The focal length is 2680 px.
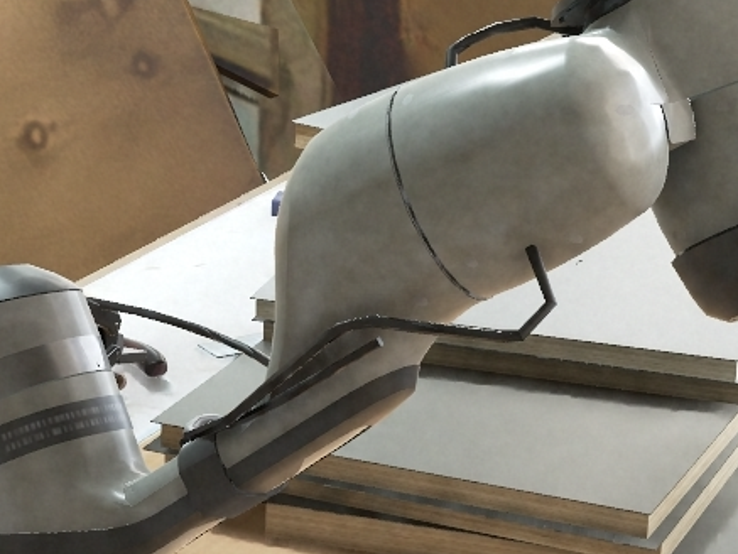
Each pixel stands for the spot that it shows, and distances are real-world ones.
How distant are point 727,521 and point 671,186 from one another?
397 mm

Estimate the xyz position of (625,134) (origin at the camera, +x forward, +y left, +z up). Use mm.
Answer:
(1220, -117, 65)

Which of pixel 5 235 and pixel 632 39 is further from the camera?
pixel 5 235

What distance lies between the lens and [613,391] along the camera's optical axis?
1721mm

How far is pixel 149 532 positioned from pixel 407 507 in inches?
12.34

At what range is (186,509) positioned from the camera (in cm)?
131.6

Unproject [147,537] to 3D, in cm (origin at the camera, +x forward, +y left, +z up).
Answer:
(132.5, 10.9, -12.9)

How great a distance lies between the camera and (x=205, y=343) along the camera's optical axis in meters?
1.951

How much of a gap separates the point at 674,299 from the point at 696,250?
0.511 meters

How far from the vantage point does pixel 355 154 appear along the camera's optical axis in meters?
1.254

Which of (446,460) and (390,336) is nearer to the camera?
(390,336)

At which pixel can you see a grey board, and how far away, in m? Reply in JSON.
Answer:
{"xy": [468, 360], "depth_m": 1.749}

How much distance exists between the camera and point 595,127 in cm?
121.4

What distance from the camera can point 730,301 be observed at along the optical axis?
1273 mm

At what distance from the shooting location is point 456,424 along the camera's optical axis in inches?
65.30

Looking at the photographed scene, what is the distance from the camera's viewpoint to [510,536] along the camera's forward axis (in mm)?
1585

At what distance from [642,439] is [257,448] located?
40.9 cm
